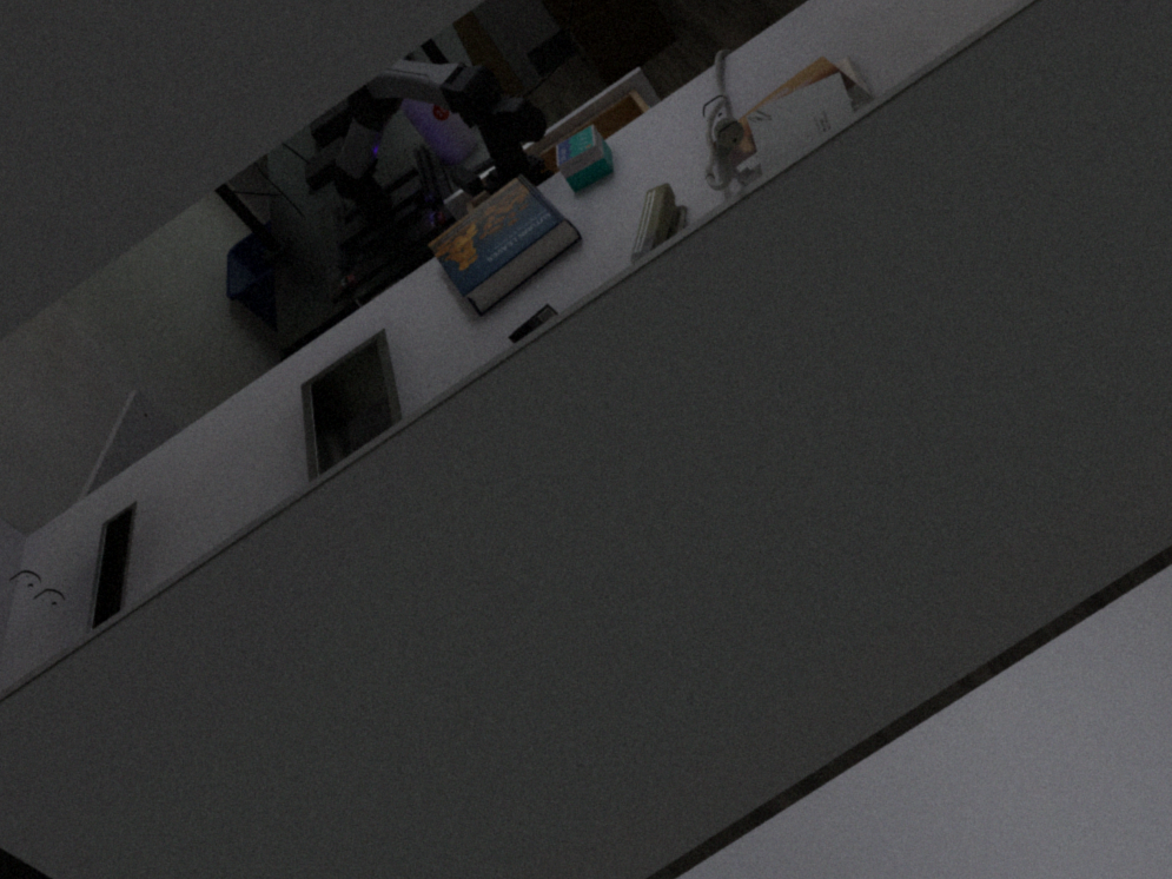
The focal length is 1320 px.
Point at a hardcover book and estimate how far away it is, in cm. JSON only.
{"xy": [515, 220], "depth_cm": 202.9}
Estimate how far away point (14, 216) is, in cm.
138.1
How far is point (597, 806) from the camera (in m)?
2.098
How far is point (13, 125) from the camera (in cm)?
133.4
